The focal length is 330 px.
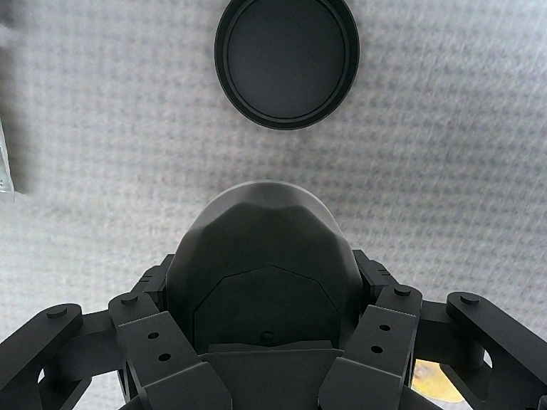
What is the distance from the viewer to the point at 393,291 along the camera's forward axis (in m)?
0.107

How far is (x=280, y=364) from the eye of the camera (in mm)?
76

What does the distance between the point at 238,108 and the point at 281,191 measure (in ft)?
0.271

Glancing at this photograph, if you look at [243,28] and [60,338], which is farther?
[243,28]

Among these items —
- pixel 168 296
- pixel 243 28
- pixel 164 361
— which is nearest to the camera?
pixel 164 361

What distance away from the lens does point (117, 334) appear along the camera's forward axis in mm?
88

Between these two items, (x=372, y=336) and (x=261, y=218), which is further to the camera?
(x=261, y=218)

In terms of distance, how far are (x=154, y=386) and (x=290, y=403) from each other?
0.026 m

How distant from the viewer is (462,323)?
0.311ft

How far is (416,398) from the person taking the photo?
0.066 m

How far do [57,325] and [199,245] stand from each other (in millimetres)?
43

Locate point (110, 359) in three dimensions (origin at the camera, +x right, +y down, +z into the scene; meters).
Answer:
(-0.048, 0.046, 0.099)

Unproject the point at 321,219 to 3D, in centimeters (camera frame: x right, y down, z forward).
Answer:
(1.8, 0.5, 12.3)

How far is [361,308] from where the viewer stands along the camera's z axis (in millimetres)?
125

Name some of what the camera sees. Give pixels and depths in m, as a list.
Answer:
- black dice container (283, 48): 0.202 m

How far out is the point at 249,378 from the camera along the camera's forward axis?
72 mm

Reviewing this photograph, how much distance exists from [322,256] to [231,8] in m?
0.153

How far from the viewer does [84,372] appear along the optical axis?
9.7 centimetres
